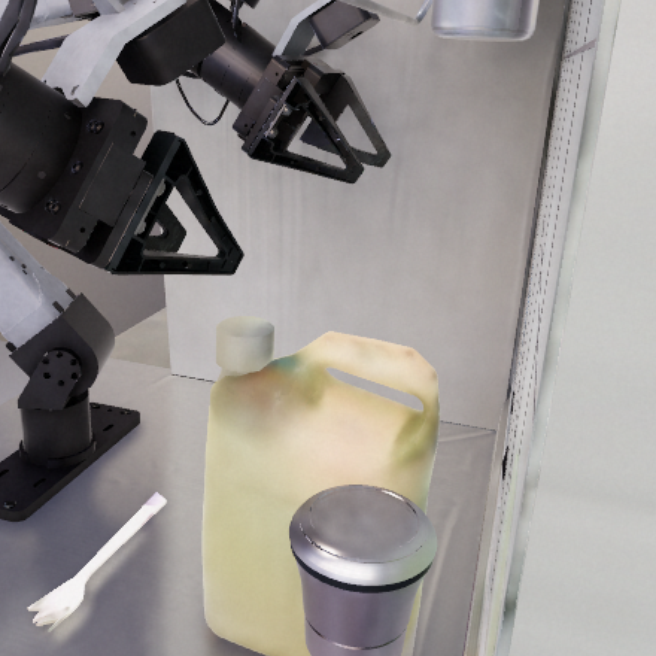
Input: When you look at this picture and think about how far things are from the camera, which would you say is nearer, the white fork @ x=70, y=597 or the surface at x=118, y=410?
Output: the white fork @ x=70, y=597
Input: Is the surface at x=528, y=264 set back farther from the camera than the surface at x=604, y=39?
Output: yes
Input: From the camera's point of view, is the surface at x=367, y=170 more than 200 centimeters away?
Output: no
Input: distance from camera to the surface at x=619, y=300? I need it in cm.
Output: 15.2 centimeters
Input: Give me the depth of the surface at x=87, y=106. I need it in cm.
Output: 31.0 centimeters
